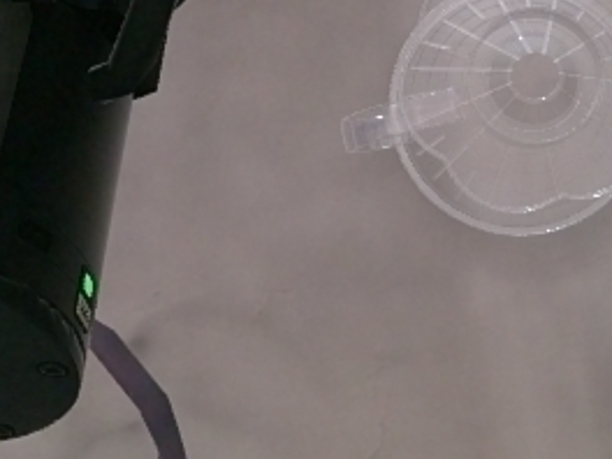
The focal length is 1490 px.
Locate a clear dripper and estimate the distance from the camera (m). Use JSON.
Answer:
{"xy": [485, 161], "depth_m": 0.535}

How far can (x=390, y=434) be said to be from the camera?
607 mm

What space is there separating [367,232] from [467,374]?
7.0 cm

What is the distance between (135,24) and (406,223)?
1.290 ft

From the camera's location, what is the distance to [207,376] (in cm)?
61.3

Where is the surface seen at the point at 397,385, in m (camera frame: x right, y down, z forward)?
(0.037, 0.063, 0.607)

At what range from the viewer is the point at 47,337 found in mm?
219

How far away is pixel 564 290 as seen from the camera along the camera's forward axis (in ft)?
1.983

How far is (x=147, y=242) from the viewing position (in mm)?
617

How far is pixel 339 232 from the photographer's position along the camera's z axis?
61.2 centimetres

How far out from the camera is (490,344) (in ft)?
1.987

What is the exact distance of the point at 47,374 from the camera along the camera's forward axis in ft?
0.746

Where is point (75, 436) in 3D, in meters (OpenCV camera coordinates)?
(-0.094, 0.084, 0.615)
